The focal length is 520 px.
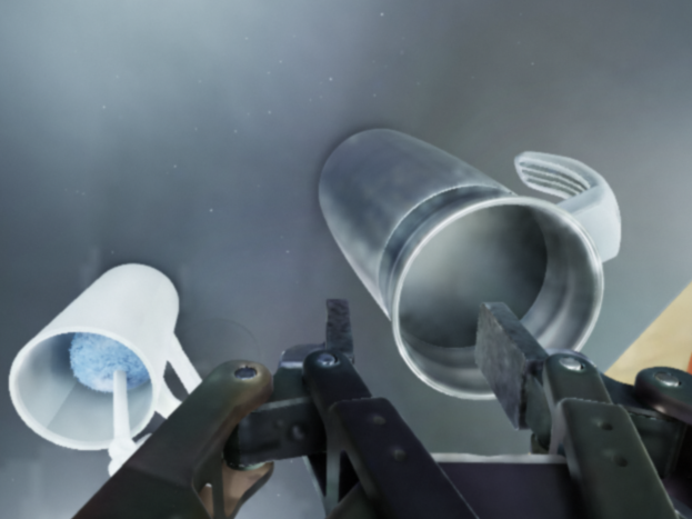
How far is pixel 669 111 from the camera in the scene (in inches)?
17.10

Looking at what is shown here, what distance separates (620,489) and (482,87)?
37.0 cm

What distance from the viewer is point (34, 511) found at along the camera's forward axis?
47.0cm

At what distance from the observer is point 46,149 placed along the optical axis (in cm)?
37.2

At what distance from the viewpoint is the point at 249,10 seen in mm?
363

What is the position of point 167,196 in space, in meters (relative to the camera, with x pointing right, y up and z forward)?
(-0.139, 0.049, 0.396)

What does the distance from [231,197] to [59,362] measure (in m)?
0.169

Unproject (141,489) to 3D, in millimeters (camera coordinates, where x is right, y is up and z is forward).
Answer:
(-32, -36, 82)

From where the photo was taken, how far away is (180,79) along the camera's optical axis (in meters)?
0.371

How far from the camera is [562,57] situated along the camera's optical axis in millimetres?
407

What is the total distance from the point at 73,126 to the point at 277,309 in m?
0.212

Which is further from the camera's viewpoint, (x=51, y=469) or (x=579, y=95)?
(x=51, y=469)

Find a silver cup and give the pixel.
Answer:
[438,235]

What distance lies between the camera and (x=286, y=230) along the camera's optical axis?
0.419 metres

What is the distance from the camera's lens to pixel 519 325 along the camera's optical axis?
15.1cm

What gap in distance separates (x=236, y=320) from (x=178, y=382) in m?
0.078

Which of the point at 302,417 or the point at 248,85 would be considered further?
the point at 248,85

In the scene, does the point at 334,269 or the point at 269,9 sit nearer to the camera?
the point at 269,9
